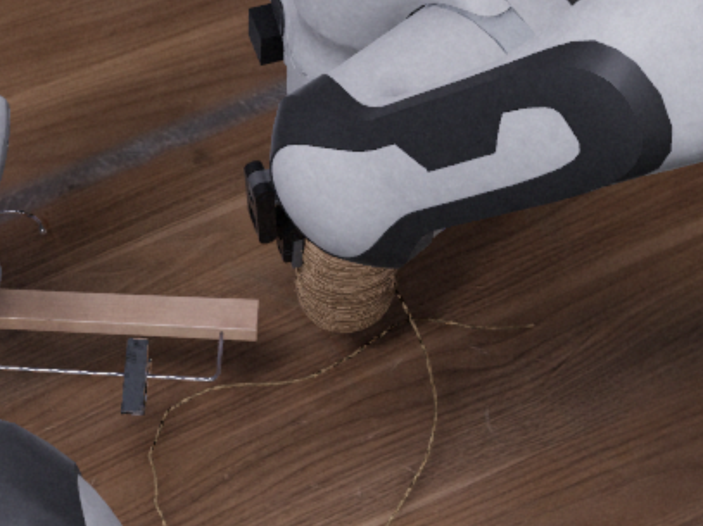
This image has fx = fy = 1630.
### Camera-to-surface at column 456, row 328 range (metres)? No need to be exact.
1.2 m

### camera to the wooden bar at pixel column 183, row 319 distance pls
Give it in metres. No need to be exact.
1.1 m

### How far would I have to move to get from the surface at column 218, row 183 to the surface at column 456, row 328 in a straight line (metres)? No need to be exact.
0.2 m

### How far is the surface at column 154, row 311 located from the surface at column 525, row 347 (metres)? No need to be exact.
0.3 m

### What's the depth of the surface at column 9, row 494 in this frame (metres)? No need to be exact.
0.4 m

